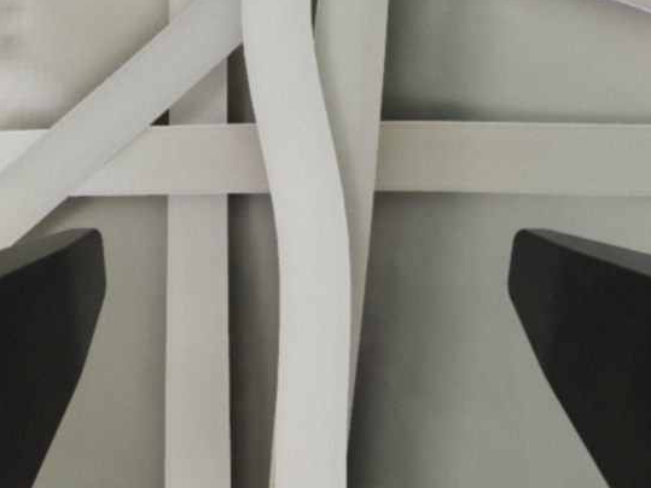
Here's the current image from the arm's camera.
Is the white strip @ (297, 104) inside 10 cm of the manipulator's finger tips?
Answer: Yes
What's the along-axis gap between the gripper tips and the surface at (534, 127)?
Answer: About 8.3 cm
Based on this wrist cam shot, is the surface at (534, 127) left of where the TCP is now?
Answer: No
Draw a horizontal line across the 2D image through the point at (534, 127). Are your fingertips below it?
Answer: Yes
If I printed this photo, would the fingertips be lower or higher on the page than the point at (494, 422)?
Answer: Higher
